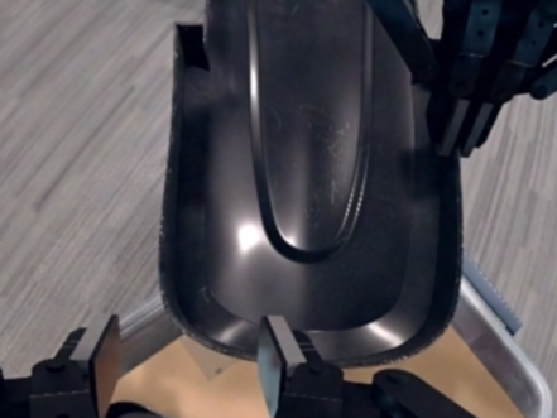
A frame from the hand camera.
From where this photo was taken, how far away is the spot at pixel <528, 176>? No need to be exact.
1.3 m
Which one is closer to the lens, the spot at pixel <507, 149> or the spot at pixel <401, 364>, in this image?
the spot at pixel <401, 364>
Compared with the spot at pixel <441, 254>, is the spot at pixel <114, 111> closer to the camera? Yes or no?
no
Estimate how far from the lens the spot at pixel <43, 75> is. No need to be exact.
1.3 m
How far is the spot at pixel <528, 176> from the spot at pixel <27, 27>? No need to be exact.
1.7 m
